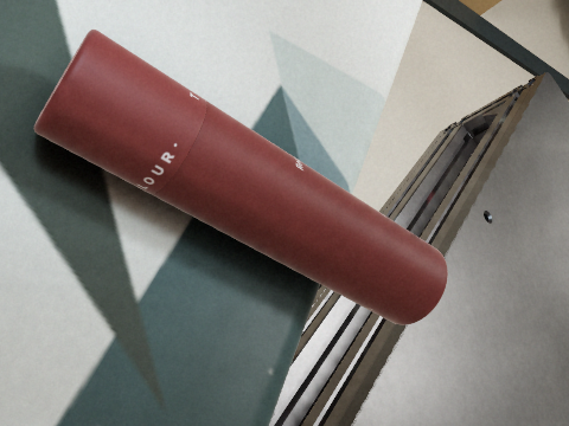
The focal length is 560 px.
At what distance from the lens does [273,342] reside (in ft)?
0.42

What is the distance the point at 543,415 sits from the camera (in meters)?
0.35

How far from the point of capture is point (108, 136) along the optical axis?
0.329ft

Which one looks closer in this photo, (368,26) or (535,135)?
(368,26)

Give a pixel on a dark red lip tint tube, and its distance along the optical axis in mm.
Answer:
[349,233], 124 mm

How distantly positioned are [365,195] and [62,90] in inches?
34.74

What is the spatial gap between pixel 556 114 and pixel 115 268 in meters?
0.54

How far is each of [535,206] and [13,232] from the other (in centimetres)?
42.4

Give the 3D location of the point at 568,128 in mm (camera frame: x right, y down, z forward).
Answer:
(279, -83, 551)

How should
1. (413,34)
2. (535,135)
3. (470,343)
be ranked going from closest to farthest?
(470,343) < (535,135) < (413,34)

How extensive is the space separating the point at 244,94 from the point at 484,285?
0.26 m

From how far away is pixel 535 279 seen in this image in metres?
0.40

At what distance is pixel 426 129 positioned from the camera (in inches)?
45.76

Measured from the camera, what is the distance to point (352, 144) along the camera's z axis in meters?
0.17

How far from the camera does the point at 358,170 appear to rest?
0.17 meters

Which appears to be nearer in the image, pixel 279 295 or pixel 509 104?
pixel 279 295

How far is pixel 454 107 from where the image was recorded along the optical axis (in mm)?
1275

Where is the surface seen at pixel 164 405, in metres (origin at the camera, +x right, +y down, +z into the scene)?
(-0.023, 0.037, 0.107)
